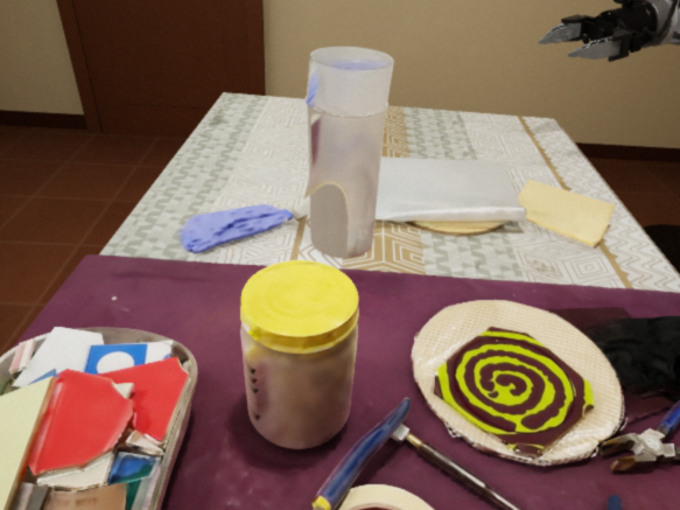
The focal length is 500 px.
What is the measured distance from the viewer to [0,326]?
5.017 feet

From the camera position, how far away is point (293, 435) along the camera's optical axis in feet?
1.341

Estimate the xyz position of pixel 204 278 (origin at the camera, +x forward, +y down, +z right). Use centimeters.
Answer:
(60.3, 2.8, -16.2)

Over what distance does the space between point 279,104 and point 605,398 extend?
2.841 feet

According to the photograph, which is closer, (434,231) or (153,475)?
(153,475)

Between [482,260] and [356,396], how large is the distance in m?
0.287

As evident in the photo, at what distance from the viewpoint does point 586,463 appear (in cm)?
43.2

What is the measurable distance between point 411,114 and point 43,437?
3.054ft

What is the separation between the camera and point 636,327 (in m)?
0.525

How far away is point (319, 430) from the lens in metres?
0.410

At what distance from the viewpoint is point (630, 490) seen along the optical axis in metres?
0.415

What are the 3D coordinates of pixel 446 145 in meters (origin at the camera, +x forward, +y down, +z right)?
(0.970, -0.212, 0.205)

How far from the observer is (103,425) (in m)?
0.358

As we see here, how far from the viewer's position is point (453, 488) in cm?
40.8

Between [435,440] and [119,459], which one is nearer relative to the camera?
[119,459]

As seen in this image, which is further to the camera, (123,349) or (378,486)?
(123,349)

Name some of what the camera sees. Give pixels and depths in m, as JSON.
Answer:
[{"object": "blue handled pliers", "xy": [644, 454], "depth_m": 0.425}, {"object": "tall translucent container", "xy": [334, 165], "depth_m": 0.576}, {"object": "flat silvery-grey rectangle", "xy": [422, 201], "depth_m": 0.745}]

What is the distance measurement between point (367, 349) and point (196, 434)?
0.610ft
